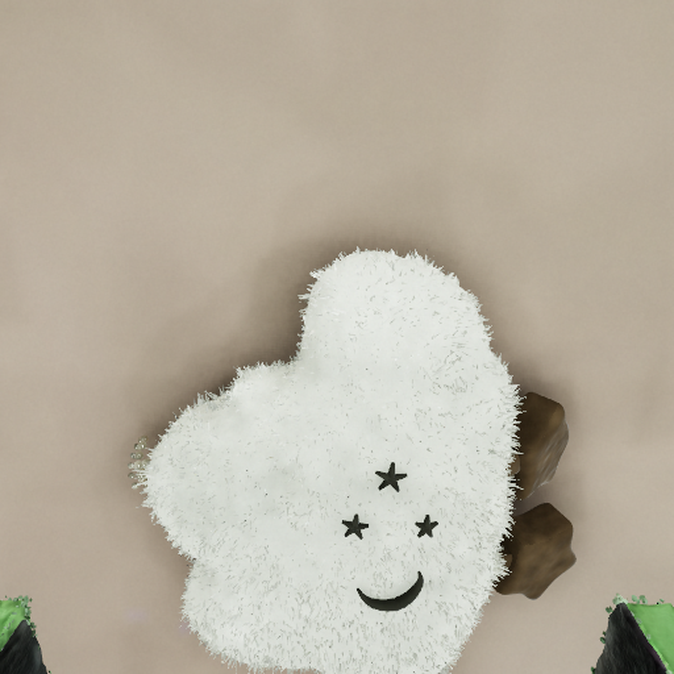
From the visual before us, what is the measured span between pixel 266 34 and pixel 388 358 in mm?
63

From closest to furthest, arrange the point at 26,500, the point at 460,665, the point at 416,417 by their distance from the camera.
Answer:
1. the point at 416,417
2. the point at 26,500
3. the point at 460,665

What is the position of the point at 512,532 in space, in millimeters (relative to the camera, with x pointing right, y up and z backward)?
(39, -44, -105)

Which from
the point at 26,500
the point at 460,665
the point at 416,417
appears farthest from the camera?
the point at 460,665

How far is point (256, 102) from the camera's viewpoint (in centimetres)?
8.9

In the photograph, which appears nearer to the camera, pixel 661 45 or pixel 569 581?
pixel 661 45

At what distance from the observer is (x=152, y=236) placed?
0.10 metres

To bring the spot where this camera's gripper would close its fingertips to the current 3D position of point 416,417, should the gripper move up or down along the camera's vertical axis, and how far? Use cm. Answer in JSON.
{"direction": "up", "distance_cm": 3.0}

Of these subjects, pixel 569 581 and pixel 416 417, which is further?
pixel 569 581

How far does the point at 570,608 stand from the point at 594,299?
0.303 feet

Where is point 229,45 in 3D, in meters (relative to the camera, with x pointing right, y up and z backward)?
(-0.020, 0.054, -0.086)

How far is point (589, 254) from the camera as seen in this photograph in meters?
0.10

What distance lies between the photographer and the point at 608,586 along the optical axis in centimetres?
13.0

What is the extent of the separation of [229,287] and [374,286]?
1.41 inches

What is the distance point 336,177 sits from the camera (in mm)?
93

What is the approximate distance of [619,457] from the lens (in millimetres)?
116

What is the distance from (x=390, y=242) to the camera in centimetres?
9.8

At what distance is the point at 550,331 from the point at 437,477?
4.5cm

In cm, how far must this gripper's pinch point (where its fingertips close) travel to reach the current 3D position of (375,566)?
0.9

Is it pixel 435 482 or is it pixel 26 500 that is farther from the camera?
pixel 26 500

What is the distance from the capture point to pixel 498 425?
8.7 cm

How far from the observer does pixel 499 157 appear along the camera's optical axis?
9.2 centimetres

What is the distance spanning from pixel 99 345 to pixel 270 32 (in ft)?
0.24

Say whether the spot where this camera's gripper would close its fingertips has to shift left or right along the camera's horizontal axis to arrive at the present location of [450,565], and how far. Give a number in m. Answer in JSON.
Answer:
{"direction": "right", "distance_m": 0.023}

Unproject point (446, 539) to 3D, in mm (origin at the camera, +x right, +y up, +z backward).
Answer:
(21, -39, -89)

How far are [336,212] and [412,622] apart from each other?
8.5 cm

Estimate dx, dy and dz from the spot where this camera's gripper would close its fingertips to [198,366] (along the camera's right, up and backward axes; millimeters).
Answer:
(-31, 37, -23)
